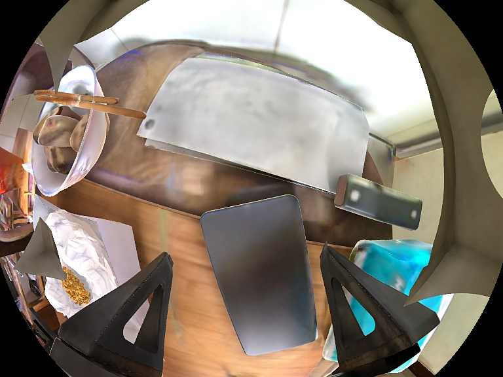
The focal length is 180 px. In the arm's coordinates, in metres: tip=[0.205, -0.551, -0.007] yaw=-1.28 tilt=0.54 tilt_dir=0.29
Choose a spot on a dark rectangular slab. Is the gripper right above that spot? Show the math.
Dark rectangular slab: at (261, 283)
Spot straight below the gripper: (246, 244)
Gap right in the image ≈ 0.012 m
Gap up in the image ≈ -0.035 m
Image right, in the arm's axes = (cos(yaw), sin(yaw)) = (cos(-1.28), sin(-1.28)) = (0.287, -0.958)
Image up, in the arm's axes = (-sin(yaw), cos(yaw)) = (0.958, 0.287)
Move = gap right · image right + gap up · image up = 0.012 · (0.287, -0.958) + (-0.035) · (0.958, 0.287) = (-0.030, -0.022) m
Target = tip + move = (0.205, -0.551) + (-0.030, -0.022) = (0.175, -0.573) m
Distance to move = √((-0.030)² + (-0.022)²) = 0.037 m
Lined up (within 0.02 m)? 0.037 ≥ 0.02, so no
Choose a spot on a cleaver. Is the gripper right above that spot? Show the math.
Cleaver: at (228, 108)
Spot straight below the gripper: (246, 244)
Gap right in the image ≈ -0.014 m
Gap up in the image ≈ 0.112 m
Image right, in the arm's axes = (cos(yaw), sin(yaw)) = (cos(-1.28), sin(-1.28)) = (0.287, -0.958)
Image up, in the arm's axes = (-sin(yaw), cos(yaw)) = (0.958, 0.287)
Move = gap right · image right + gap up · image up = -0.014 · (0.287, -0.958) + 0.112 · (0.958, 0.287) = (0.103, 0.046) m
Target = tip + move = (0.205, -0.551) + (0.103, 0.046) = (0.308, -0.505) m
Distance to move = √(0.103² + 0.046²) = 0.113 m
Lined up (within 0.02 m)? 0.113 ≥ 0.02, so no
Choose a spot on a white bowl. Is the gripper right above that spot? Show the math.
White bowl: at (89, 143)
Spot straight below the gripper: (246, 244)
Gap right in the image ≈ -0.124 m
Gap up in the image ≈ 0.078 m
Image right, in the arm's axes = (cos(yaw), sin(yaw)) = (cos(-1.28), sin(-1.28)) = (0.287, -0.958)
Image up, in the arm's axes = (-sin(yaw), cos(yaw)) = (0.958, 0.287)
Move = gap right · image right + gap up · image up = -0.124 · (0.287, -0.958) + 0.078 · (0.958, 0.287) = (0.039, 0.141) m
Target = tip + move = (0.205, -0.551) + (0.039, 0.141) = (0.244, -0.410) m
Distance to move = √(0.039² + 0.141²) = 0.146 m
Lined up (within 0.02 m)? 0.146 ≥ 0.02, so no
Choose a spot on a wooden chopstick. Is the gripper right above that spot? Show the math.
Wooden chopstick: at (79, 103)
Spot straight below the gripper: (246, 244)
Gap right in the image ≈ -0.136 m
Gap up in the image ≈ 0.112 m
Image right, in the arm's axes = (cos(yaw), sin(yaw)) = (cos(-1.28), sin(-1.28)) = (0.287, -0.958)
Image up, in the arm's axes = (-sin(yaw), cos(yaw)) = (0.958, 0.287)
Move = gap right · image right + gap up · image up = -0.136 · (0.287, -0.958) + 0.112 · (0.958, 0.287) = (0.068, 0.162) m
Target = tip + move = (0.205, -0.551) + (0.068, 0.162) = (0.273, -0.389) m
Distance to move = √(0.068² + 0.162²) = 0.176 m
Lined up (within 0.02 m)? 0.176 ≥ 0.02, so no
